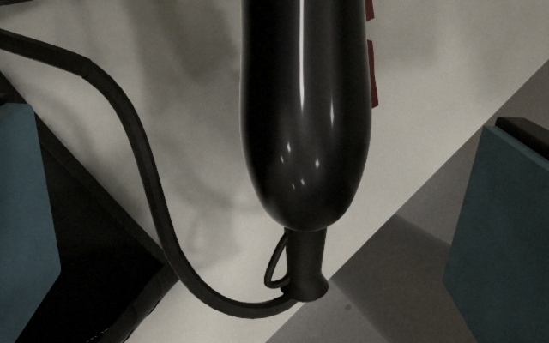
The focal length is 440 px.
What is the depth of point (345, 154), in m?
0.128
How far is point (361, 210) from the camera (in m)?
0.239
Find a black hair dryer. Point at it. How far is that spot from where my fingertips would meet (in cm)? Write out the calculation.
Where the fingertips would meet: pixel (257, 201), depth: about 6.8 cm
Black hair dryer: pixel (298, 131), depth: about 12.2 cm
Ahead = object depth - fingertip depth = 12.2 - 6.8 = 5.4 cm
Right of the fingertips: about 0.9 cm
Down from the fingertips: about -1.6 cm
Total distance = sqrt(ahead^2 + right^2 + down^2) = sqrt(5.4^2 + 0.9^2 + (-1.6)^2) = 5.7 cm
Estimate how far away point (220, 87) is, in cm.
20.5
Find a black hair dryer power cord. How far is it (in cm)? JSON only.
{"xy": [156, 200], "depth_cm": 13.6}
